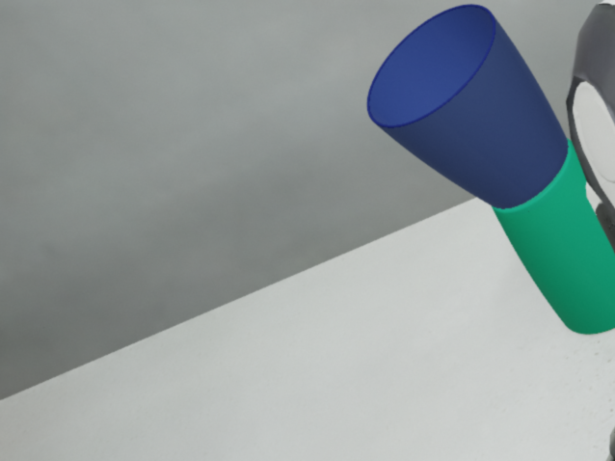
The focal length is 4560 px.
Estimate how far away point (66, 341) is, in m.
2.66
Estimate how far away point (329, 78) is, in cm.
247.0
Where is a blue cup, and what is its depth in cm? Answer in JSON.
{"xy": [454, 101], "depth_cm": 216.8}
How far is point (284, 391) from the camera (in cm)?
241.6
